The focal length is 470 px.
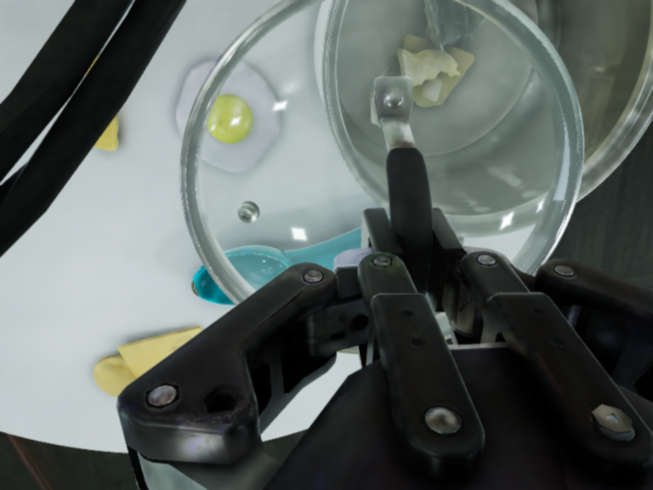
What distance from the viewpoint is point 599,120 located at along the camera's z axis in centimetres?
26.9

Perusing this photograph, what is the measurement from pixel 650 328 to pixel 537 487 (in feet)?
0.180

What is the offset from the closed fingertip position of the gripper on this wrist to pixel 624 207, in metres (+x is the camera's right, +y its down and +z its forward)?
(0.756, -0.093, 1.076)

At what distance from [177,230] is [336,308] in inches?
9.91

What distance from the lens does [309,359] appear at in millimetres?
122

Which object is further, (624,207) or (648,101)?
(624,207)

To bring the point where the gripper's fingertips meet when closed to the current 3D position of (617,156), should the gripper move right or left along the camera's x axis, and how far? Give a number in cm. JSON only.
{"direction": "right", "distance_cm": 13.0}

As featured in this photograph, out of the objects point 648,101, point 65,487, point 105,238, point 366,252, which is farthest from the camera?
point 65,487

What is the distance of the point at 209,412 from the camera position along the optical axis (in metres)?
0.081

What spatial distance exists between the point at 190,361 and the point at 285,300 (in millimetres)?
27

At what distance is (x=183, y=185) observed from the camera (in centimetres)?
19.1

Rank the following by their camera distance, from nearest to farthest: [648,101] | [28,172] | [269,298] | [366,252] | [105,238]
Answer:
1. [28,172]
2. [269,298]
3. [366,252]
4. [648,101]
5. [105,238]

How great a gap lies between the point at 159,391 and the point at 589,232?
4.567ft

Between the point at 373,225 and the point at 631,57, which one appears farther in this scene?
the point at 631,57

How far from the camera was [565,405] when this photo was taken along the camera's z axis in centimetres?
7.4

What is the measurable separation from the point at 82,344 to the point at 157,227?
0.120 meters

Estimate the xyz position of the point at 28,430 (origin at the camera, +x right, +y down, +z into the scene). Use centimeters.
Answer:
(-25.2, 15.7, 40.1)

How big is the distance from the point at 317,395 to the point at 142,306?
0.173 m

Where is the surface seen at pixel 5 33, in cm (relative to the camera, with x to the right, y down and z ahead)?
(-18.5, -12.2, 27.3)

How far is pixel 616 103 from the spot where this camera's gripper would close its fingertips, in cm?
17.7

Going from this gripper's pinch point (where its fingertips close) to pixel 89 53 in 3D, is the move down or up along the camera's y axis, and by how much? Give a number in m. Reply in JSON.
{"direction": "up", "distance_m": 0.017}

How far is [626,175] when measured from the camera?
1.201 m

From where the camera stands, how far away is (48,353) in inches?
14.58

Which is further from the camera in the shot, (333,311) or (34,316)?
(34,316)

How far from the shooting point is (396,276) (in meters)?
0.116

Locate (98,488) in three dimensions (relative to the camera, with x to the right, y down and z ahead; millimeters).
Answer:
(-692, 738, 1435)

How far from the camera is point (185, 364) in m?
0.087
